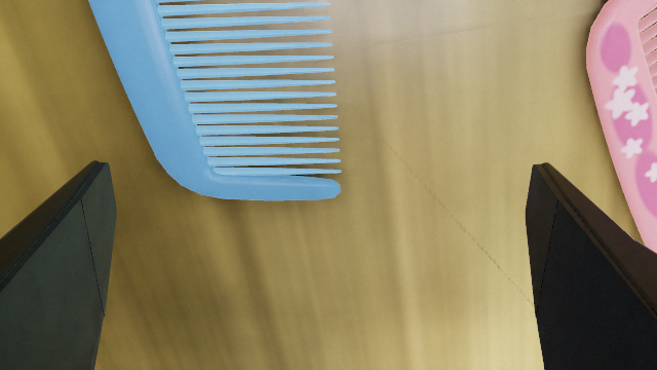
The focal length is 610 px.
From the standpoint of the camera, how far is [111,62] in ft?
0.47

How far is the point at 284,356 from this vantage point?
7.57 inches

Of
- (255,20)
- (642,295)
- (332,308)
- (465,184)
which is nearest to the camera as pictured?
(642,295)

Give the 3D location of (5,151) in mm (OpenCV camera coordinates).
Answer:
(-82, -8, 155)

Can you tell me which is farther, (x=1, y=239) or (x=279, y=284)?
(x=279, y=284)

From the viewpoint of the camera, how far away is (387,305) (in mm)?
182

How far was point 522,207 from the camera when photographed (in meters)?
0.16

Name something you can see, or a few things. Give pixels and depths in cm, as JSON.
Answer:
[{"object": "blue comb", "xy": [165, 113], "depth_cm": 14.5}]

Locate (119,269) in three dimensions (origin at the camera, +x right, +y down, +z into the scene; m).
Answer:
(-0.059, 0.024, 0.175)

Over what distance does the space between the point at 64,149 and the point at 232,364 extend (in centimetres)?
8.5

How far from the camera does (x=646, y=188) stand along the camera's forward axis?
0.16m

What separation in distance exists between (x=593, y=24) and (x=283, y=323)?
0.383 ft

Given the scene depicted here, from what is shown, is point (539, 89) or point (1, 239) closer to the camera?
point (1, 239)

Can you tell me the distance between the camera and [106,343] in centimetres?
18.9

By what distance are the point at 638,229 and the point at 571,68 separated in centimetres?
5.4

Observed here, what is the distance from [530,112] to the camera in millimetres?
150

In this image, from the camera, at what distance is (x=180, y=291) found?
7.04 inches

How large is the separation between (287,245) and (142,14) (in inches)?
2.81
